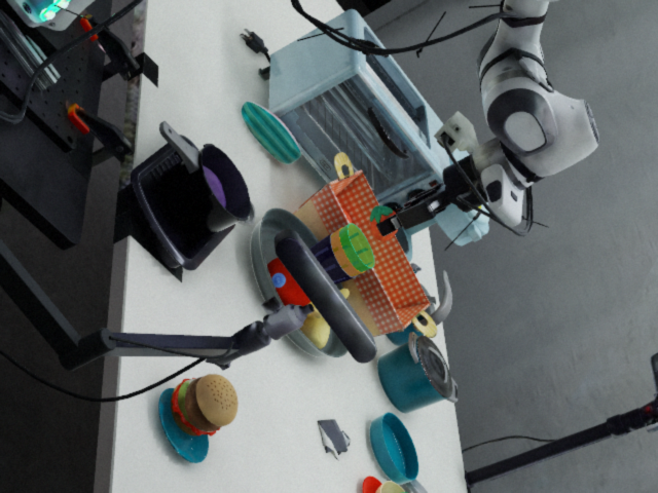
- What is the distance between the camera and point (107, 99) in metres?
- 3.58 metres.
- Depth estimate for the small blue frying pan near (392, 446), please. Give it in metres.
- 2.16 metres.
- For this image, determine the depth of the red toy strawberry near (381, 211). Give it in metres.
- 2.04 metres.
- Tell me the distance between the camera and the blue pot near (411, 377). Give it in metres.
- 2.21 metres.
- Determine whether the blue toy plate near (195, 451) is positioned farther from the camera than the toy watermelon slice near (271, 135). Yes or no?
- No.
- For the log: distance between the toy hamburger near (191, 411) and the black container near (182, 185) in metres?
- 0.35 metres.
